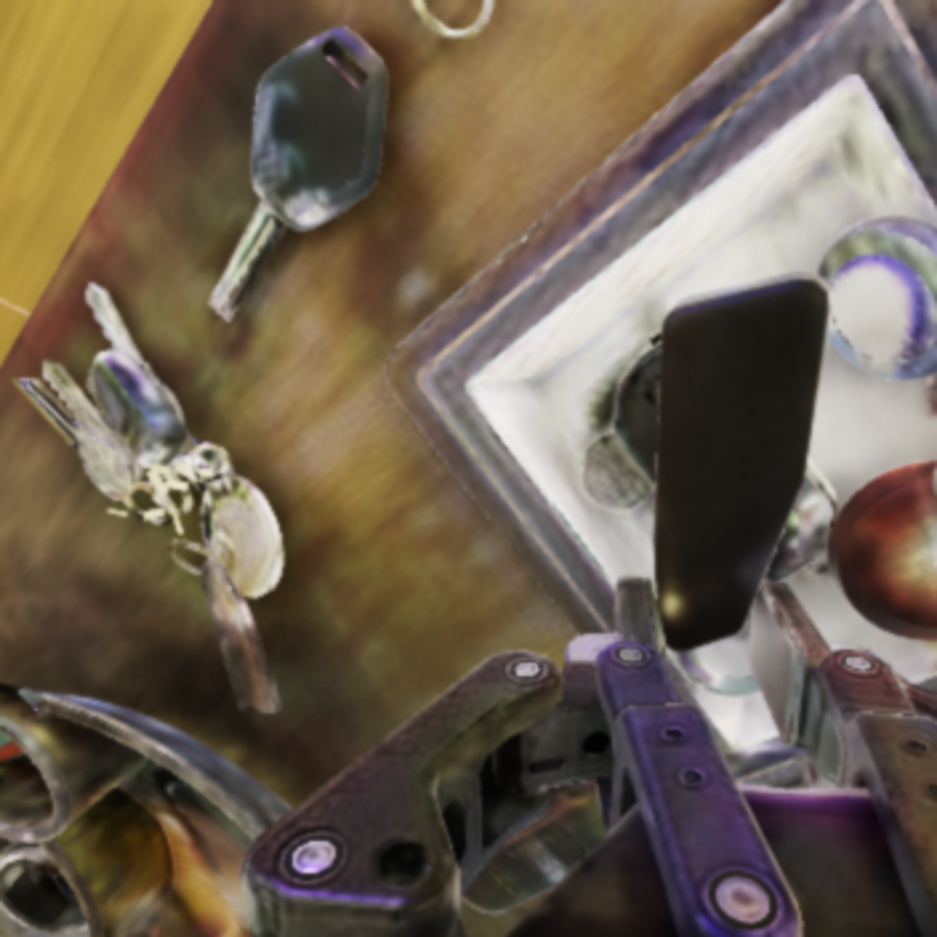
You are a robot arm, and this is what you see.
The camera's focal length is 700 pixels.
Estimate how much forward motion is left before the fingertips draw even with the dark grey car key at column 307, row 110.
Answer:
4.2 centimetres
State the lateral offset of the dark grey car key at column 307, row 110 with respect to the gripper tips.
Answer:
9.7 centimetres to the left
In the gripper's own coordinates, how far up or down is the dark grey car key at column 307, row 110 from its approach axis?
Answer:
11.8 centimetres up
